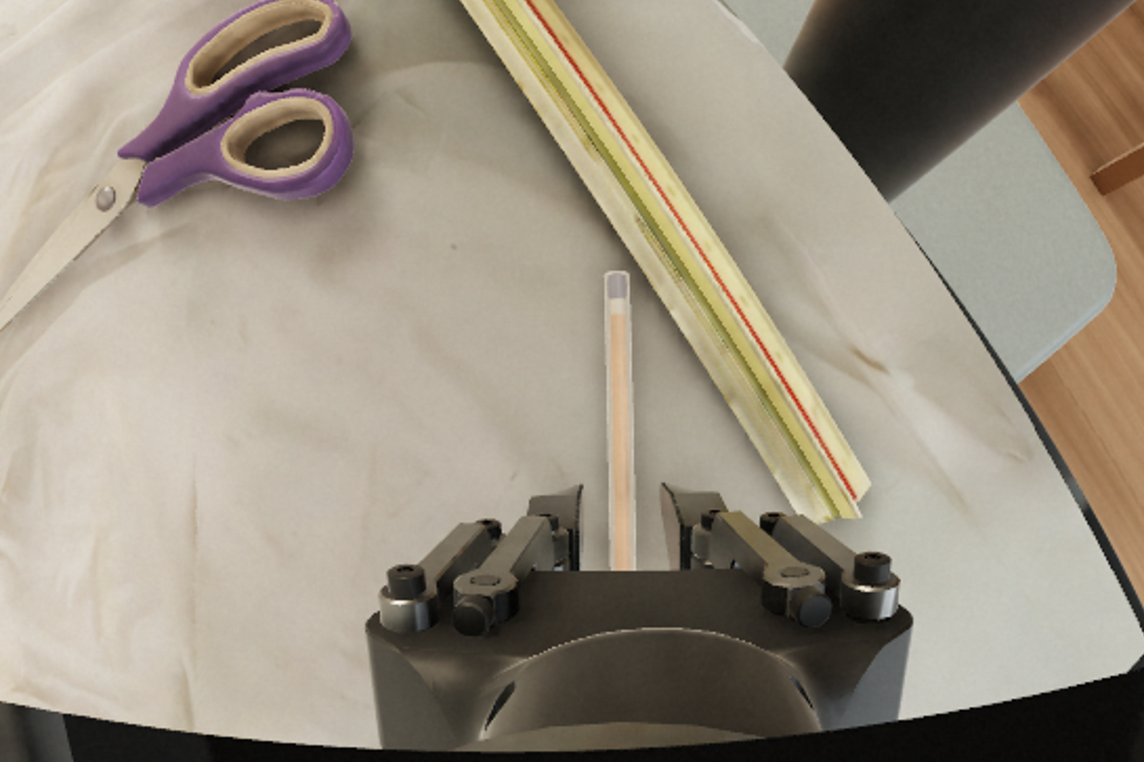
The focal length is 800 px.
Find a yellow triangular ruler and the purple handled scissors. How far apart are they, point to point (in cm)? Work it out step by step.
Yellow triangular ruler: pixel (624, 192), depth ≈ 24.0 cm
Purple handled scissors: pixel (185, 127), depth ≈ 24.9 cm
Offset in the image plane ≈ 15.4 cm
Depth offset = 24.9 − 24.0 = 0.9 cm
Total distance = √(offset in the image plane² + depth offset²) = √(15.4² + 0.9²) = 15.4 cm
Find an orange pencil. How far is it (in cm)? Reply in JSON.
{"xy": [624, 437], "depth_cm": 24.1}
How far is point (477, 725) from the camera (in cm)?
10.5
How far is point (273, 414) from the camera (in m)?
0.251
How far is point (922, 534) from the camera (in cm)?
24.4
